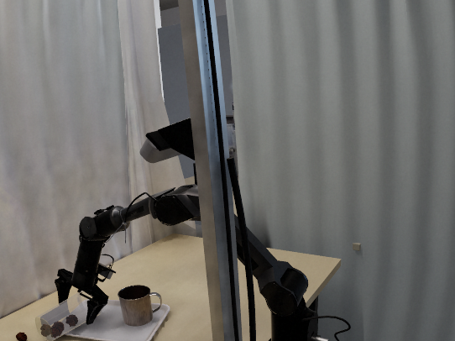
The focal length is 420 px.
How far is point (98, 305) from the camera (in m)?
0.993
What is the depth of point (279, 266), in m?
0.809
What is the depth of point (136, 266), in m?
1.417
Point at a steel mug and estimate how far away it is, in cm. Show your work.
Position in the image: (135, 313)
Edges: (137, 284), (145, 324)
Span in the image = √((145 - 137)² + (324 - 284)²) = 41 px
Physical span ≈ 10.8 cm
Distance = focal length · physical span / span in the image = 420 · 10.8 / 41 = 110.6 cm
